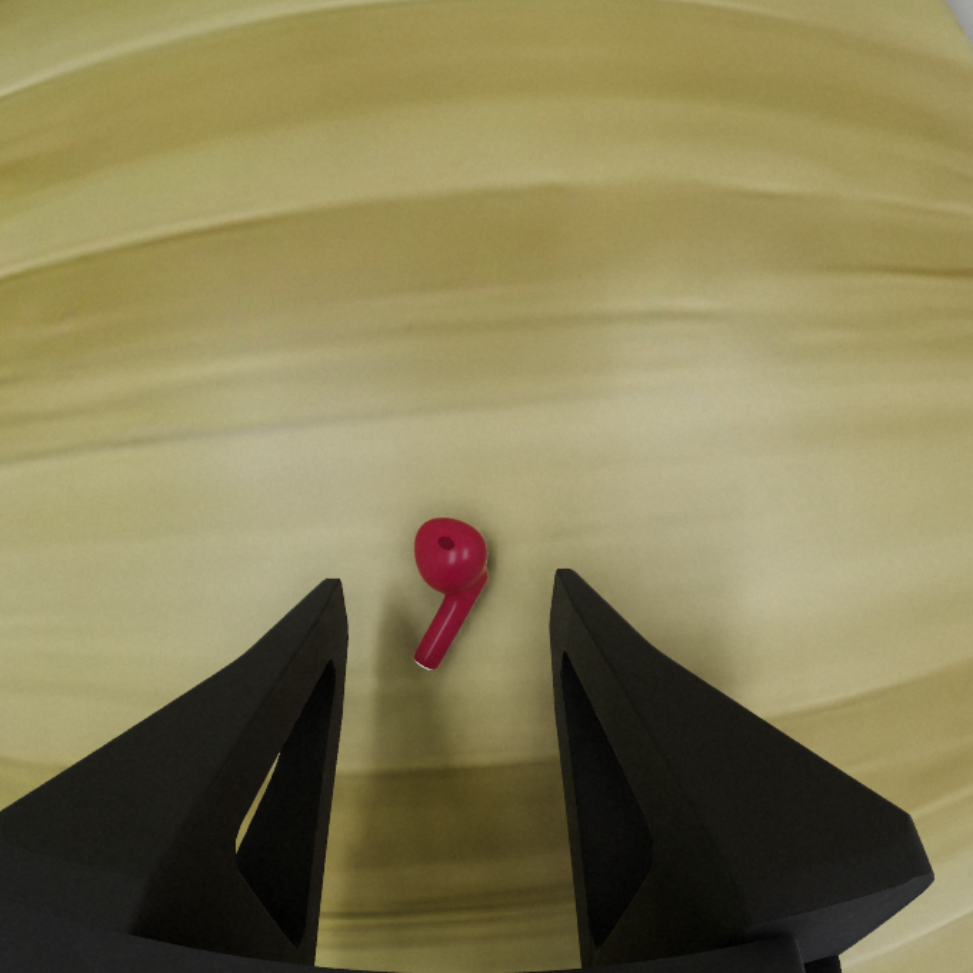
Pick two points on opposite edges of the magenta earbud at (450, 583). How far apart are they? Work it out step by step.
Real span ~ 2.8 cm
Opposite edges: (450, 645), (451, 518)
Span in pixels = sqrt((451 - 450)**2 + (645 - 518)**2) = 127 px
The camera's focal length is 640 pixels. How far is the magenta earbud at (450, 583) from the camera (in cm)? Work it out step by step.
Distance from the camera = focal length * real span / span in pixels = 640 * 2.8 / 127 = 14.1 cm
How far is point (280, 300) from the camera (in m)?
0.15
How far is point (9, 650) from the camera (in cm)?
14.0
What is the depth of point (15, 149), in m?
0.16
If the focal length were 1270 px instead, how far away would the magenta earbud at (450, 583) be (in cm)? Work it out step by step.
Distance from the camera = focal length * real span / span in pixels = 1270 * 2.8 / 127 = 28.0 cm
